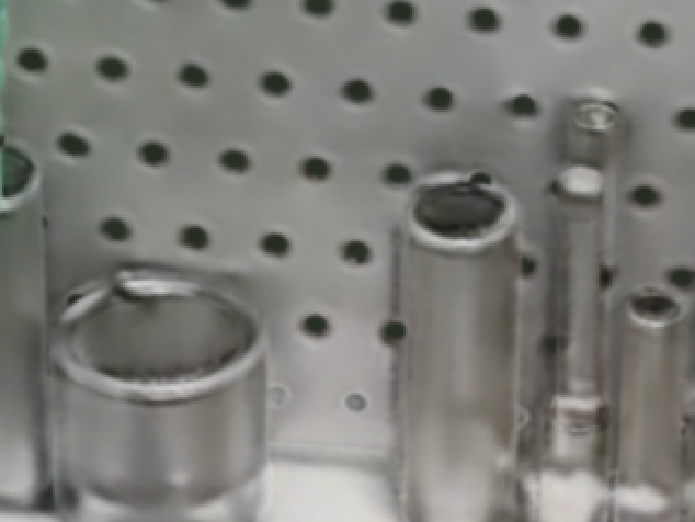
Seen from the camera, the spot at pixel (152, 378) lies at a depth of 100.8 centimeters.
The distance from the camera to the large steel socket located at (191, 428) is 97.2 centimeters.
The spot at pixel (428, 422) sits 98.0 centimeters from the camera.
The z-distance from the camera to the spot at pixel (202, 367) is 100.4 centimeters.
